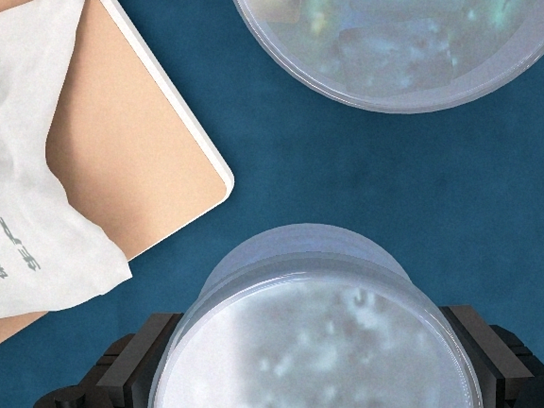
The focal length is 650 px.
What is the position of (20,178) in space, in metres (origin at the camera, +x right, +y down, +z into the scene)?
(-0.082, -0.008, 0.215)

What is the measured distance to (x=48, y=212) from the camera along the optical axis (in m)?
0.214

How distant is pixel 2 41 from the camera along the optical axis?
22.5cm

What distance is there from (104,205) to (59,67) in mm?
53

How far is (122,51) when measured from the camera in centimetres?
23.2

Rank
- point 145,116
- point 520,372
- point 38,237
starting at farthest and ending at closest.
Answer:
1. point 145,116
2. point 38,237
3. point 520,372

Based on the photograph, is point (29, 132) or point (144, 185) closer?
point (29, 132)

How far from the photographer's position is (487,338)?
0.416ft

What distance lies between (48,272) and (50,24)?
8.4 centimetres

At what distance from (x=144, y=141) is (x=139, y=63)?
2.8cm

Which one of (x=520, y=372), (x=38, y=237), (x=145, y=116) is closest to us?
(x=520, y=372)

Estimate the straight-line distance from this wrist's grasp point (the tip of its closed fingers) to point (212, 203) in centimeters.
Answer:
10.3

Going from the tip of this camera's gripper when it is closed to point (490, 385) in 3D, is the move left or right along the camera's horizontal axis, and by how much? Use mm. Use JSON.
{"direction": "right", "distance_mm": 29}

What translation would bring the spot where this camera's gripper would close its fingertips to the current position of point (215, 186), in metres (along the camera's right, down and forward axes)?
(-0.030, -0.040, 0.090)

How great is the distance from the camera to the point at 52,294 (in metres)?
0.222

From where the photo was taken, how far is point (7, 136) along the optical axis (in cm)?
21.5

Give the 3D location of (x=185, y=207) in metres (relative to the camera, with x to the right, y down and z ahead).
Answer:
(-0.032, 0.001, 0.244)

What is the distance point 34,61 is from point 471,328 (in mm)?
169

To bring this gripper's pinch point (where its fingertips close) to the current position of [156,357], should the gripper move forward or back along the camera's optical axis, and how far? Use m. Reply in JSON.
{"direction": "back", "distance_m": 0.022}

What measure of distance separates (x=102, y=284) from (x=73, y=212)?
28 mm

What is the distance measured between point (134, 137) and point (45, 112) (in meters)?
0.032

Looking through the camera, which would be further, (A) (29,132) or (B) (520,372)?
(A) (29,132)

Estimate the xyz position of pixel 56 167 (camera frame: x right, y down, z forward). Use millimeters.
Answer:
(-80, -13, 243)

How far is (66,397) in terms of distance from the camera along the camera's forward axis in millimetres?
107

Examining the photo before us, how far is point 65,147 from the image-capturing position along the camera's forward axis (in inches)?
9.49

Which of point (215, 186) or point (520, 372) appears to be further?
point (215, 186)

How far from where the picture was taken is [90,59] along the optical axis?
0.233 m
